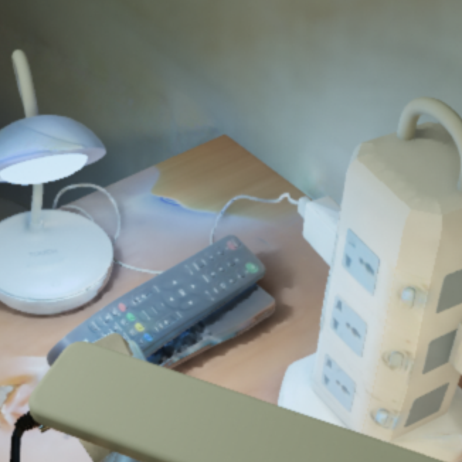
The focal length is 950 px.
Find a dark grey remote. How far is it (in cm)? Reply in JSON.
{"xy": [172, 309], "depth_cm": 79.3}
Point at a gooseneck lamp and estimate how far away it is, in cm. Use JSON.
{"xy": [27, 257], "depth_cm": 84.9}
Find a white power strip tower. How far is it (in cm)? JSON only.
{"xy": [420, 296], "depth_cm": 60.0}
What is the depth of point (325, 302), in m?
0.684
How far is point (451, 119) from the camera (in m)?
0.558
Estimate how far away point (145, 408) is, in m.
0.352
